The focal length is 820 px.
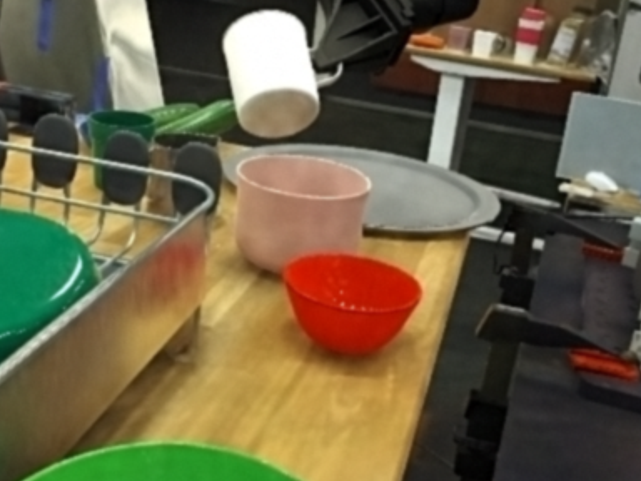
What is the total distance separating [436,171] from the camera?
3.752ft

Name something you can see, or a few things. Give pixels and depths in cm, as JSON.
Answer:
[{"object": "white cup", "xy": [284, 92], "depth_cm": 64.3}, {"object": "red bowl", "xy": [323, 296], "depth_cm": 69.1}, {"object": "pink mug", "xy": [277, 211], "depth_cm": 72.6}]

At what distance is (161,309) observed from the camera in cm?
50.9

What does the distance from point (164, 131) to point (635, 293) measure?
2.008 ft

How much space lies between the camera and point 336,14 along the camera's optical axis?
0.728m

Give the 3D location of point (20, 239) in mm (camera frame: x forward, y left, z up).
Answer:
(545, 197, 1)

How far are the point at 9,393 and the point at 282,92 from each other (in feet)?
1.170

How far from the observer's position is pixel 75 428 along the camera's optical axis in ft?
1.375

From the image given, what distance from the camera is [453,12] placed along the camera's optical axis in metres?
0.790

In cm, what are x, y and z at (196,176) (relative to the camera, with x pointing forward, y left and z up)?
(64.1, 9.7, 5.0)

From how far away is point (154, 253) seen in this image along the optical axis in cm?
48.8

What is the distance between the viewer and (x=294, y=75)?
0.649 metres

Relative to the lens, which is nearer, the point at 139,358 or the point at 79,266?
the point at 139,358

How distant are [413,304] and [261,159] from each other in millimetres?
266

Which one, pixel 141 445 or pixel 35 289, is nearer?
pixel 141 445

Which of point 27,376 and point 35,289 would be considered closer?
point 27,376

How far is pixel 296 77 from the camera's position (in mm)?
649

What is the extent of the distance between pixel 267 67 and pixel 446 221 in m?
0.389
